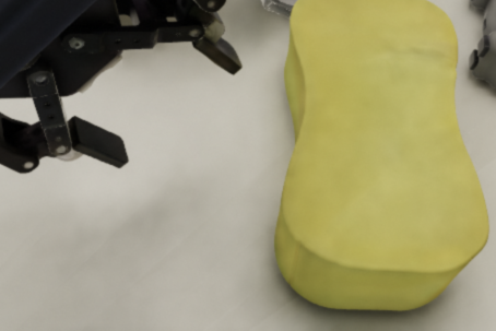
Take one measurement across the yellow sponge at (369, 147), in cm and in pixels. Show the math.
Physical span ≈ 10.8 cm
Edge pixels: (295, 143), (468, 154)
Span in pixels = √((468 − 295)² + (154 − 143)²) = 173 px
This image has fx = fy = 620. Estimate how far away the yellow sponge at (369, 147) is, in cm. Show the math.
Distance = focal length × physical span / span in pixels = 620 × 10.8 / 173 = 38.7 cm
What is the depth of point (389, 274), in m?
0.339
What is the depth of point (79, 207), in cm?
40.2
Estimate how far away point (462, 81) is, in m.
0.511
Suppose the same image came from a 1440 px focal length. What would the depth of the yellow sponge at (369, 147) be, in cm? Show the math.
Distance = focal length × physical span / span in pixels = 1440 × 10.8 / 173 = 89.9 cm
